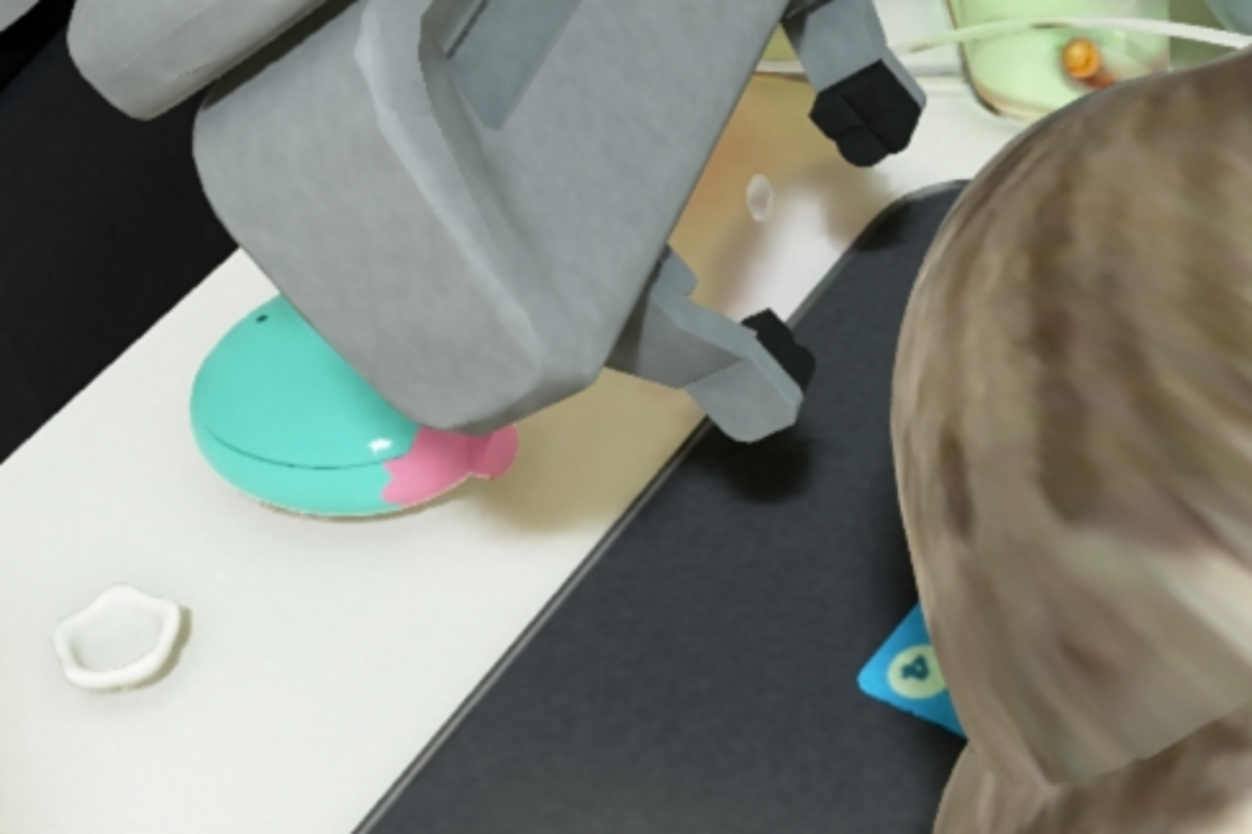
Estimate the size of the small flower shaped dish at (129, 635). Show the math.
True size: about 2.9 cm
Edge pixels: (64, 675), (176, 600)
Size in pixels = sqrt((176 - 64)^2 + (675 - 600)^2) = 135 px
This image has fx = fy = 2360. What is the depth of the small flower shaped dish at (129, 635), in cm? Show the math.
Depth = focal length * true size / size in pixels = 2360 * 2.9 / 135 = 50.7 cm
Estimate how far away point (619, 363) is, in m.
0.438
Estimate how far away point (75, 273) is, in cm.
77.0
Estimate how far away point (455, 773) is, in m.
0.489
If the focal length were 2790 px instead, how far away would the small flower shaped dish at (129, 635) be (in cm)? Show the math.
Depth = focal length * true size / size in pixels = 2790 * 2.9 / 135 = 59.9 cm
